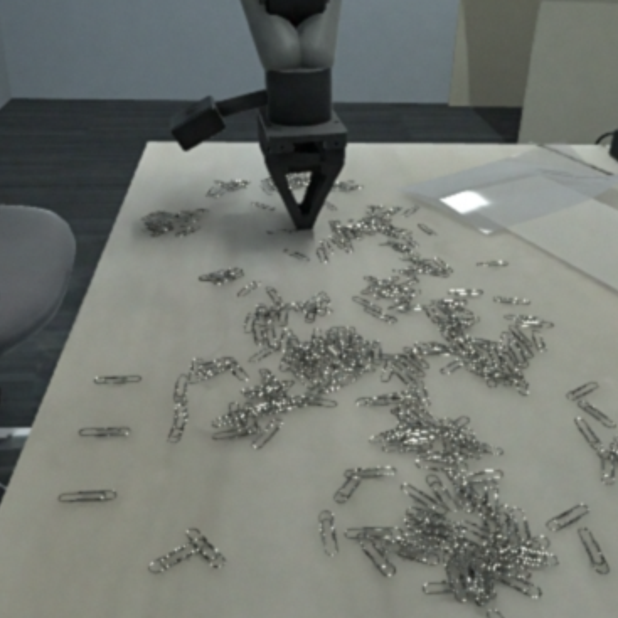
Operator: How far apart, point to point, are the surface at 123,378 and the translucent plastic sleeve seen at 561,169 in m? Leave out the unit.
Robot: 0.545
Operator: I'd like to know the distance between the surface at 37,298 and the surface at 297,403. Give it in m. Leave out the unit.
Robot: 0.745
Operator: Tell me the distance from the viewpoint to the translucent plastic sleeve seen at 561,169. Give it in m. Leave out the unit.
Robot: 0.802
